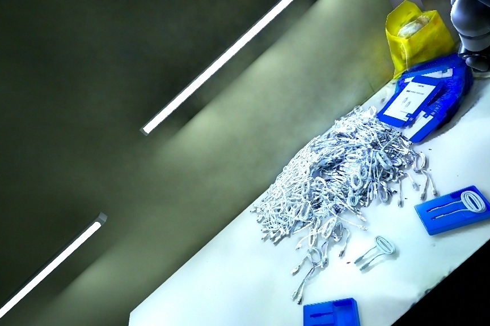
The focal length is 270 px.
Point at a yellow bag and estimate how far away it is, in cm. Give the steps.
Pixel: (419, 34)
Edge pixels: (399, 5), (425, 63)
Size in pixels = √((425 - 399)² + (63 - 5)²) = 64 px
True size ≈ 24.5 cm
Distance = focal length · true size / size in pixels = 270 · 24.5 / 64 = 103.4 cm
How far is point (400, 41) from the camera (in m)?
1.044
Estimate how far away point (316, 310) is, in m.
0.728
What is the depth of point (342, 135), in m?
1.116
